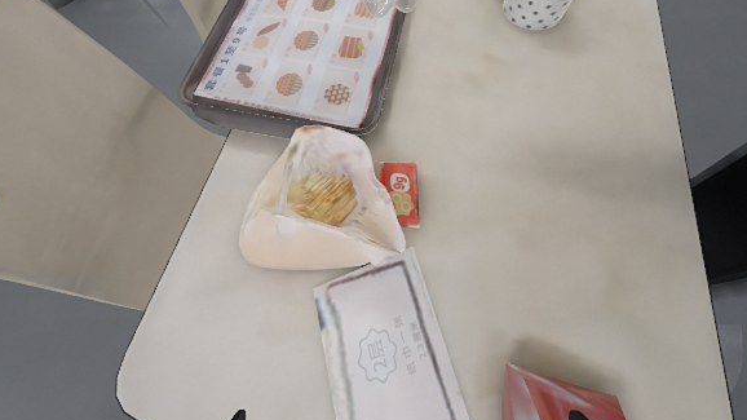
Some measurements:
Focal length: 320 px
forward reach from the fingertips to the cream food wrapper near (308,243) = 204 mm
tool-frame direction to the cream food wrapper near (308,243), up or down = down
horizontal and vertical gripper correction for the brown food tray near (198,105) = 243 mm left / 36 mm up
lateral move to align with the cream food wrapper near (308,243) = 71 mm left
